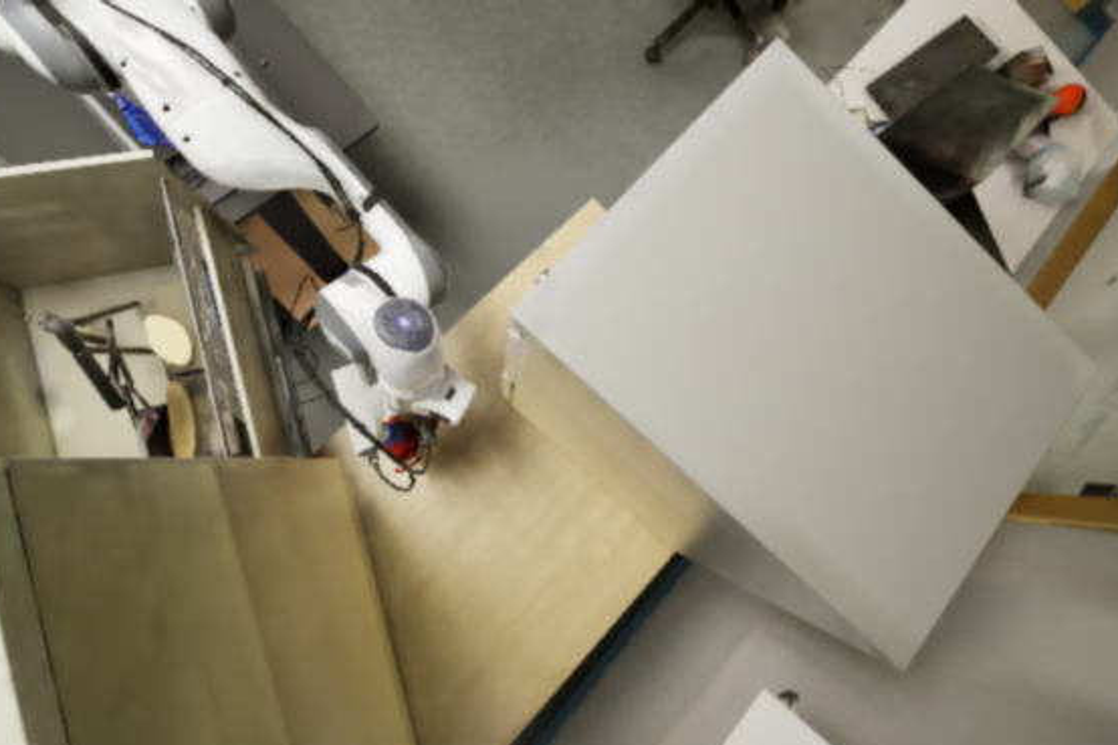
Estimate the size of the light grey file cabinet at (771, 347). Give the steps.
True size ≈ 46.7 cm
Endpoints: (621, 197), (978, 554)
Size in pixels = sqrt((978 - 621)^2 + (554 - 197)^2) = 505 px
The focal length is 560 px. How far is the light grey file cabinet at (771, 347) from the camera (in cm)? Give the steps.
Depth = focal length * true size / size in pixels = 560 * 46.7 / 505 = 51.8 cm
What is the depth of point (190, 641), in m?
0.455
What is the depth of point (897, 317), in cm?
53.8
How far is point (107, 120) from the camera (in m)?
1.093
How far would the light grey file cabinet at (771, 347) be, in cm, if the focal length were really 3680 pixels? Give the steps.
Depth = focal length * true size / size in pixels = 3680 * 46.7 / 505 = 340.3 cm
